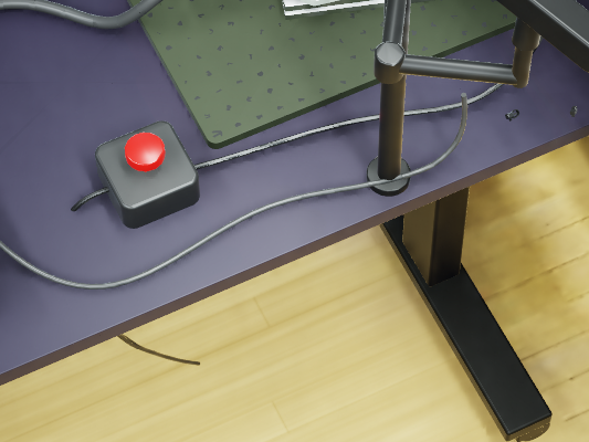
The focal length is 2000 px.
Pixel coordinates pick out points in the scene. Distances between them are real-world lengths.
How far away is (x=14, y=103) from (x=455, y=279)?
983 mm

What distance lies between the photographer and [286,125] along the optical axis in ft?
7.186

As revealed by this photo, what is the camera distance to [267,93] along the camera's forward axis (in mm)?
2197

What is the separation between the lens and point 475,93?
7.255 feet

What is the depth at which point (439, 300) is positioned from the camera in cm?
297.4

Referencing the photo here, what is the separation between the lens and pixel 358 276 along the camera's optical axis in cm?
310.5

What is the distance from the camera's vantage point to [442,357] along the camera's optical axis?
3032mm

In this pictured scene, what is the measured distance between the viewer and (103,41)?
2.249 m

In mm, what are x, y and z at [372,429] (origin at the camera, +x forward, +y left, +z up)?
(2973, -116, -309)

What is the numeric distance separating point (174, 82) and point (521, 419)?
3.007ft

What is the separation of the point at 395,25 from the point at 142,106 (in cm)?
45.6

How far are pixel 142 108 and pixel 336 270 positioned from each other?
959 millimetres

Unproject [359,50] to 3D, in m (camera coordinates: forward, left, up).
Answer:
(2.226, -0.072, 0.190)

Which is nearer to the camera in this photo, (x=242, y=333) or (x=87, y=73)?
(x=87, y=73)

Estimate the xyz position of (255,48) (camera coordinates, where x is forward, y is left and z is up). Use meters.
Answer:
(2.228, 0.043, 0.192)

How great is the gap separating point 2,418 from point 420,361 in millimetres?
632

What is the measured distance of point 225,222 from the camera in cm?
212.7

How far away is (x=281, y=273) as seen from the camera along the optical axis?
3109 mm

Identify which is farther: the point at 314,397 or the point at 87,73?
the point at 314,397

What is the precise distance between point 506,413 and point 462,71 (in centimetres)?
116.9
